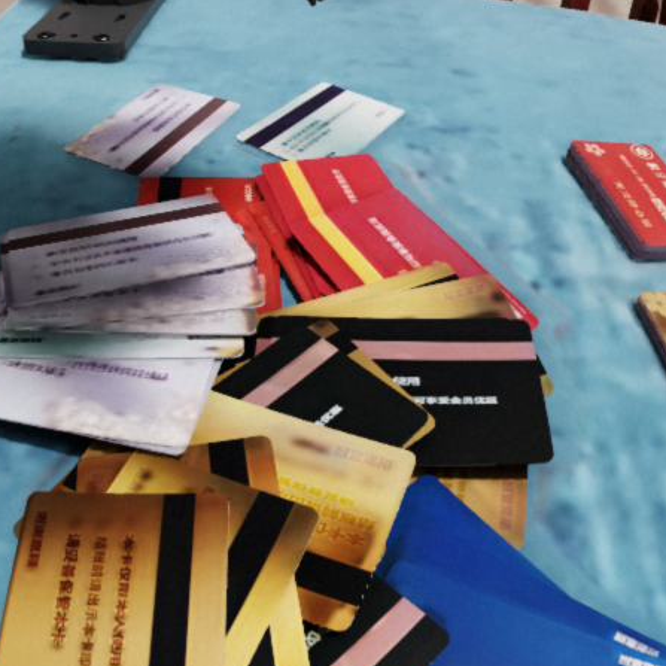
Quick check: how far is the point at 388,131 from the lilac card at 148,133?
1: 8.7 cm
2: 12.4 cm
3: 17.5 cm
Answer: 2: 12.4 cm
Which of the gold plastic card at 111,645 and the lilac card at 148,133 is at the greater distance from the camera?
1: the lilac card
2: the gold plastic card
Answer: 1: the lilac card
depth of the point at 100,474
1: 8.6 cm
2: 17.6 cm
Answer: 2: 17.6 cm
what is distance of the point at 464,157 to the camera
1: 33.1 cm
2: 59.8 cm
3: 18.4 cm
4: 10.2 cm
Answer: 1: 33.1 cm
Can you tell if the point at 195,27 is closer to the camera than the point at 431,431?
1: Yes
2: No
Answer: 2: No
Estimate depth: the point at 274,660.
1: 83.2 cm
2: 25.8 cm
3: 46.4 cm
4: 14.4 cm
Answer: 4: 14.4 cm
